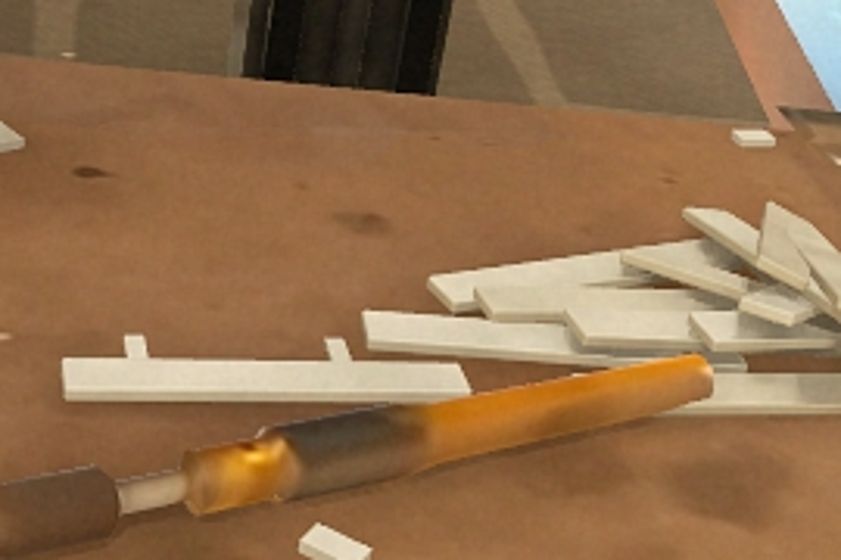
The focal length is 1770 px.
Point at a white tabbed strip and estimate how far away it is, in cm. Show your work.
Location: (356, 374)
Edge pixels: (59, 368), (460, 372)
Apparent span = √((460 - 59)² + (372 - 368)²) = 401 px
Physical span ≈ 8.6 cm
Depth = focal length × physical span / apparent span = 1770 × 8.6 / 401 = 38.0 cm
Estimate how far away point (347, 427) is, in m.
0.34
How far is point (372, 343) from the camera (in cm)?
38.9
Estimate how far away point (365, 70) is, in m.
0.90
